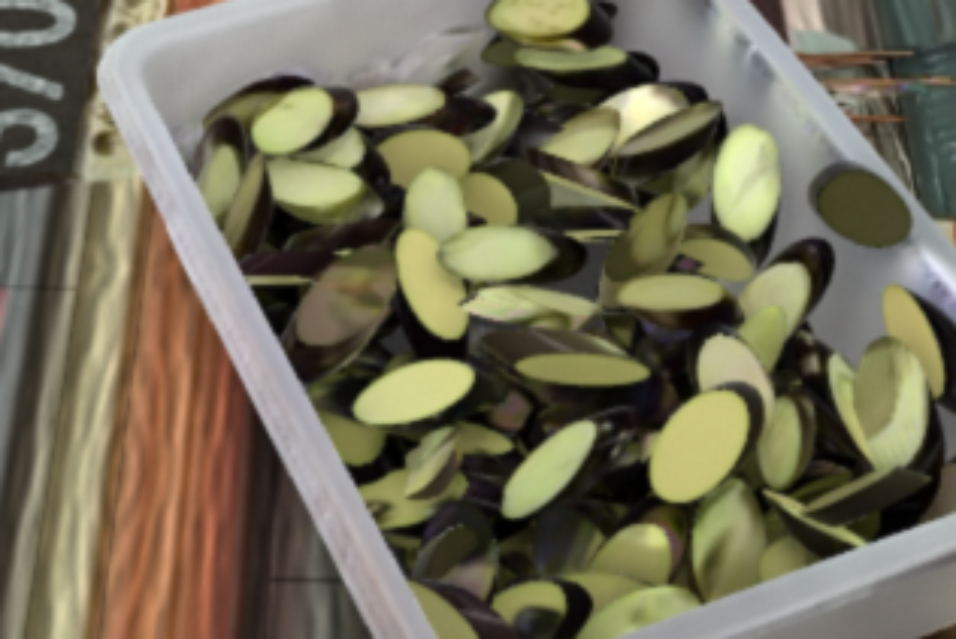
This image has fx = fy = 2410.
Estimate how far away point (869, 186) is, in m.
0.83
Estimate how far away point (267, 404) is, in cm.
76.4
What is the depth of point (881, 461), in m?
0.80
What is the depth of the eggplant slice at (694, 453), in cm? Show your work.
Actual size ~ 4.9 cm
Opposite edges: (656, 491), (757, 391)
Size in pixels = sqrt((757 - 656)**2 + (491 - 391)**2) = 142 px
Distance from the camera = focal length * actual size / size in pixels = 2410 * 4.9 / 142 = 83.2 cm
